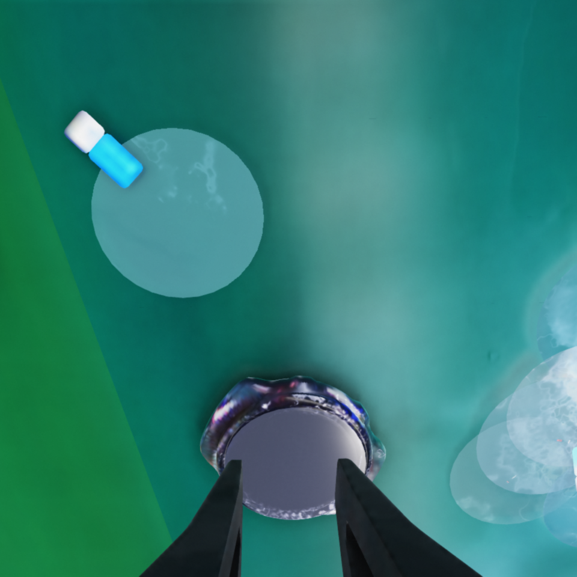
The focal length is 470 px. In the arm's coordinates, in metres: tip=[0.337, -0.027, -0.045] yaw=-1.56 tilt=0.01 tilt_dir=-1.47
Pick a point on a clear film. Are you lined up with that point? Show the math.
Clear film: at (175, 235)
Spot straight below the gripper: (286, 440)
Error right in the picture ≈ -0.029 m
Error up in the picture ≈ 0.056 m
Picture right, in the arm's axes = (cos(yaw), sin(yaw)) = (cos(-1.56), sin(-1.56)) = (0.011, -1.000)
Picture up, in the arm's axes = (-sin(yaw), cos(yaw)) = (1.000, 0.011)
Move = error right × picture right + error up × picture up = -0.029 × (0.011, -1.000) + 0.056 × (1.000, 0.011) = (0.056, 0.030) m
New position = tip + move = (0.337, -0.027) + (0.056, 0.030) = (0.393, 0.003) m
Distance to move = √(0.056² + 0.030²) = 0.064 m
Lined up (within 0.02 m)? 0.064 ≥ 0.02, so no
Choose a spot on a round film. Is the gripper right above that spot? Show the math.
Round film: at (546, 457)
Spot straight below the gripper: (286, 440)
Error right in the picture ≈ 0.082 m
Error up in the picture ≈ -0.013 m
Picture right, in the arm's axes = (cos(yaw), sin(yaw)) = (cos(-1.56), sin(-1.56)) = (0.011, -1.000)
Picture up, in the arm's axes = (-sin(yaw), cos(yaw)) = (1.000, 0.011)
Move = error right × picture right + error up × picture up = 0.082 × (0.011, -1.000) + (-0.013) × (1.000, 0.011) = (-0.012, -0.082) m
New position = tip + move = (0.337, -0.027) + (-0.012, -0.082) = (0.325, -0.109) m
Distance to move = √((-0.012)² + (-0.082)²) = 0.083 m
Lined up (within 0.02 m)? 0.083 ≥ 0.02, so no
